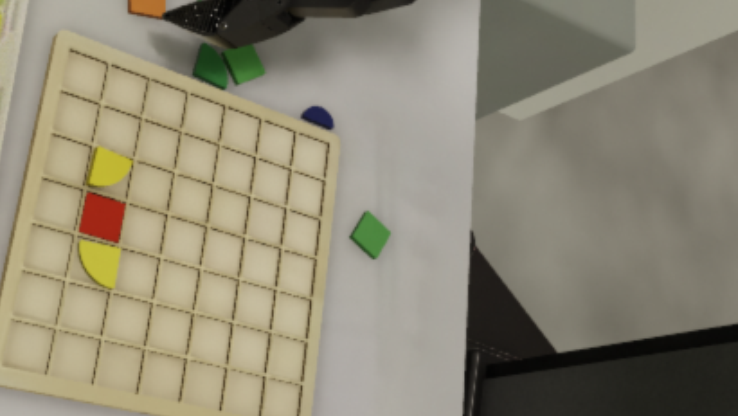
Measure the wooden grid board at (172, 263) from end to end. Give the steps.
Physical size ~ 23.0 cm
Opposite edges: (142, 414), (208, 84)
Apparent size = sqrt((208 - 142)**2 + (414 - 84)**2) = 337 px
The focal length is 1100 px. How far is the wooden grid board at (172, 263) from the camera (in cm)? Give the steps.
Depth = focal length * physical size / apparent size = 1100 * 23.0 / 337 = 75.1 cm
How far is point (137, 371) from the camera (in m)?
0.692
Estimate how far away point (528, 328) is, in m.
1.531
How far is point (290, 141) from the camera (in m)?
0.807
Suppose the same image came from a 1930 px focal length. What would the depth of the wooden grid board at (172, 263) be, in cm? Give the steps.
Depth = focal length * physical size / apparent size = 1930 * 23.0 / 337 = 131.7 cm
